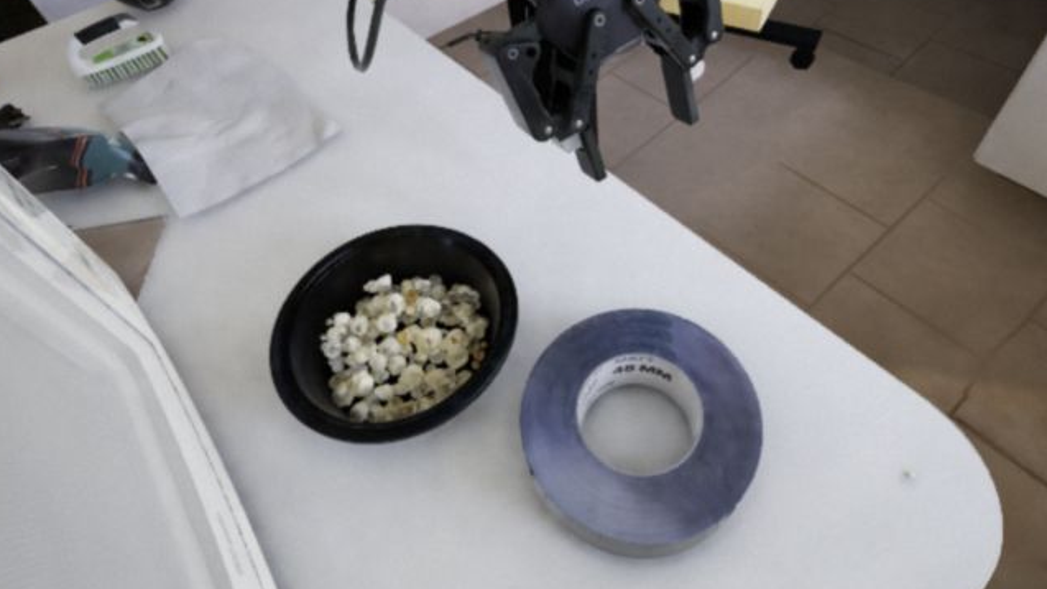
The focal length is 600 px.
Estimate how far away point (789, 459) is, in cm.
41.0
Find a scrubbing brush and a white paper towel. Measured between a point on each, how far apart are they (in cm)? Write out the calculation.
Scrubbing brush: pixel (117, 63), depth ≈ 75.8 cm
White paper towel: pixel (258, 122), depth ≈ 69.1 cm
Offset across the image ≈ 22.7 cm
Depth offset = 75.8 − 69.1 = 6.7 cm
Distance = √(offset across the image² + depth offset²) = √(22.7² + 6.7²) = 23.7 cm
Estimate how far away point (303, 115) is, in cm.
68.7
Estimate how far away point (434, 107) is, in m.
0.688
